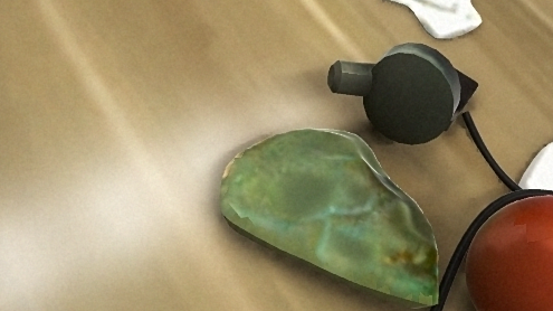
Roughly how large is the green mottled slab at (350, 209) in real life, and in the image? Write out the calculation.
True span: about 11.3 cm
Edge pixels: (235, 155), (437, 251)
Span in pixels = sqrt((437 - 235)^2 + (251 - 155)^2) = 224 px
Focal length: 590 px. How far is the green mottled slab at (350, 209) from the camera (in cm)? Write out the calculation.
Depth = focal length * true span / span in pixels = 590 * 11.3 / 224 = 29.8 cm
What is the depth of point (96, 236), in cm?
28.9
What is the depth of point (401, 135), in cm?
33.7
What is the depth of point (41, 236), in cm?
28.4
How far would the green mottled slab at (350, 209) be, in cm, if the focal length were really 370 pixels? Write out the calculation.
Depth = focal length * true span / span in pixels = 370 * 11.3 / 224 = 18.7 cm
